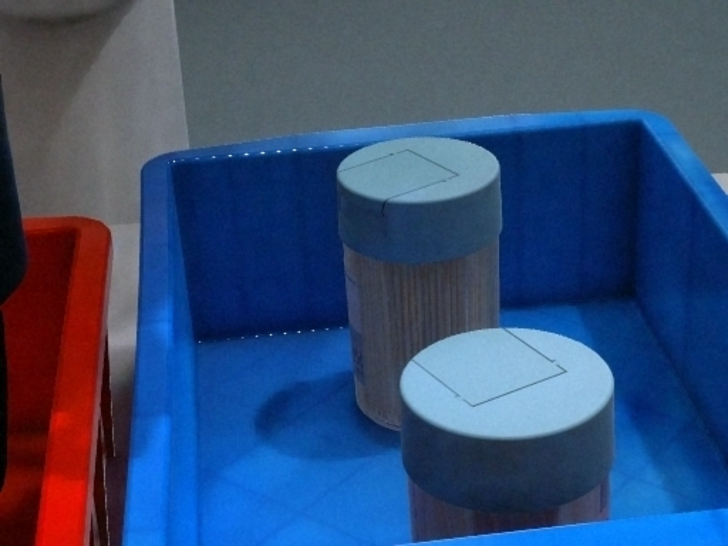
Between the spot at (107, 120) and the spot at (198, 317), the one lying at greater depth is the spot at (107, 120).
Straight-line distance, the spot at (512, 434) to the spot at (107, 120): 96.0 centimeters.
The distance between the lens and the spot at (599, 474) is 36.1 centimeters.
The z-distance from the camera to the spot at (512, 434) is 34.7 centimeters.
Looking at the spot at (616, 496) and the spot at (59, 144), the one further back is the spot at (59, 144).
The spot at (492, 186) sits 47.1 centimeters from the camera.
